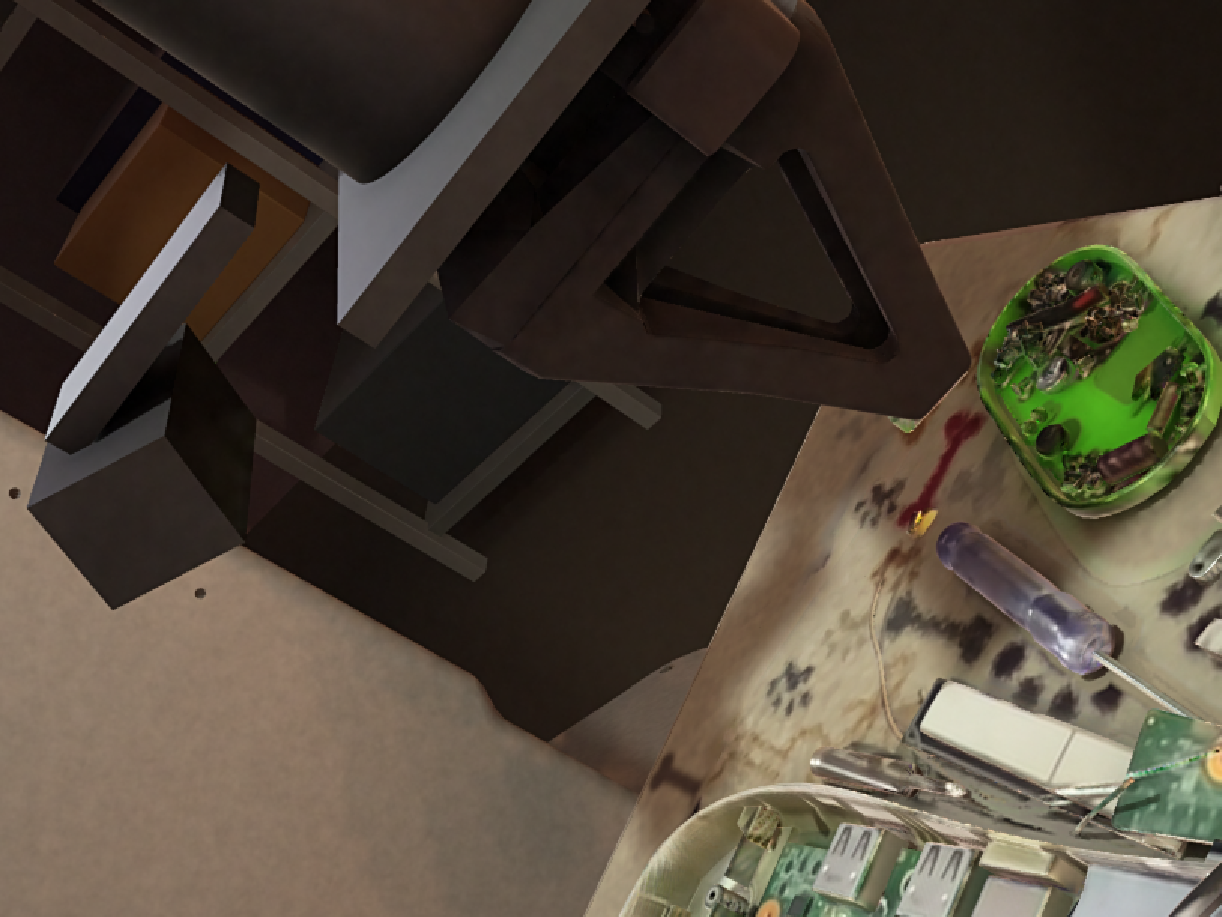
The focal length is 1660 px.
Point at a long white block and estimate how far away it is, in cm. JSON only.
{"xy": [1049, 758], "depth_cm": 28.5}
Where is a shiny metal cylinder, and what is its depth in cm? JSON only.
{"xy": [839, 764], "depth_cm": 33.3}
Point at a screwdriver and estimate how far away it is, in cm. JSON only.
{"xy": [1072, 630], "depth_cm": 29.5}
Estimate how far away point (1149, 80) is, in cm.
178.2
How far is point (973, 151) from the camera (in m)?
2.00
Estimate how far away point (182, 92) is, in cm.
197.1
